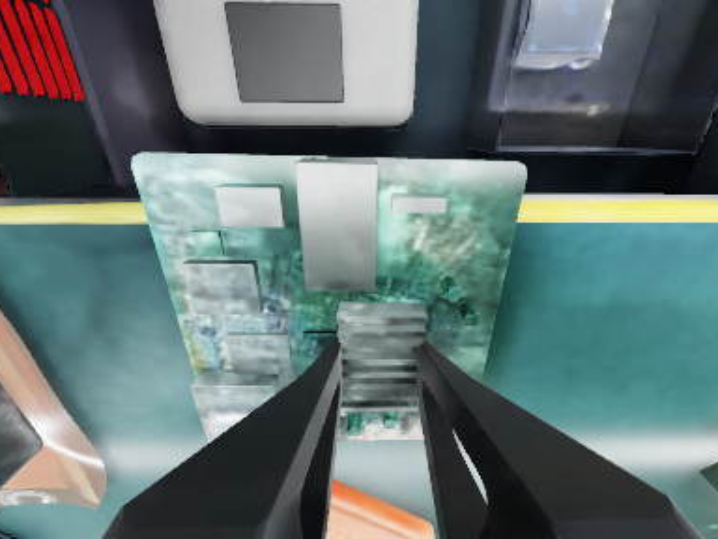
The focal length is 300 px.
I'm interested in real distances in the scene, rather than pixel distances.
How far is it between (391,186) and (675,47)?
94.5 cm

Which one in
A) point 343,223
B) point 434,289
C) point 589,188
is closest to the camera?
point 343,223

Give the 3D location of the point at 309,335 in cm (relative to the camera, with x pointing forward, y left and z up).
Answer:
(11.0, 1.7, -2.4)

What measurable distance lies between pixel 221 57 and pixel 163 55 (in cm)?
27.3

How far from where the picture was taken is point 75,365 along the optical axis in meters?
0.153

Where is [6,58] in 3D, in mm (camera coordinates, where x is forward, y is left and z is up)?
(436, 473, 285)

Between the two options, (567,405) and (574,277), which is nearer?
(574,277)

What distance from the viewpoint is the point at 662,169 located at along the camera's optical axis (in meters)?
0.703

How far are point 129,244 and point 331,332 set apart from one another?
0.088 metres

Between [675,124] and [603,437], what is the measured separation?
2.611 ft

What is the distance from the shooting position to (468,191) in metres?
0.088

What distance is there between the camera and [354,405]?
114 millimetres

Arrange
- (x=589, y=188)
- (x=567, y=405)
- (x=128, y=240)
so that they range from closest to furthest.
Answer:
(x=128, y=240), (x=567, y=405), (x=589, y=188)

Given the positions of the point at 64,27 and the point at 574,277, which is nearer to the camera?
the point at 574,277

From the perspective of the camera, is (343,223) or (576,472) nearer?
(576,472)

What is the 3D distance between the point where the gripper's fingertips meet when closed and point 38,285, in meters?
0.146

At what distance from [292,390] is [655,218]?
0.472ft

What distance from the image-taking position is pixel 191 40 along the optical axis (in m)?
0.553

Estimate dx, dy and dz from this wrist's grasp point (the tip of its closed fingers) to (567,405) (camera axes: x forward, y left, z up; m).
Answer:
(0.038, -0.103, -0.041)

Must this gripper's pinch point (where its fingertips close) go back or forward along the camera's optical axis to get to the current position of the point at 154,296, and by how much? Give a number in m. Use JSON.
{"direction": "forward", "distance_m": 0.022}

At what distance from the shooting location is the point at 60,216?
120mm

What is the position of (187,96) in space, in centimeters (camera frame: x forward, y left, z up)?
(59.1, 32.2, 33.1)

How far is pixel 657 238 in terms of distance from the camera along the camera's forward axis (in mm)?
111

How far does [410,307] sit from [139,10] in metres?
0.903

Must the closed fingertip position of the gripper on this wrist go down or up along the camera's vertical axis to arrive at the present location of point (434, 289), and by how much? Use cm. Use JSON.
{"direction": "up", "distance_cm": 2.4}

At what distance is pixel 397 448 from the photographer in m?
0.169

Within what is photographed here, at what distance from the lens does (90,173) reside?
0.563 m
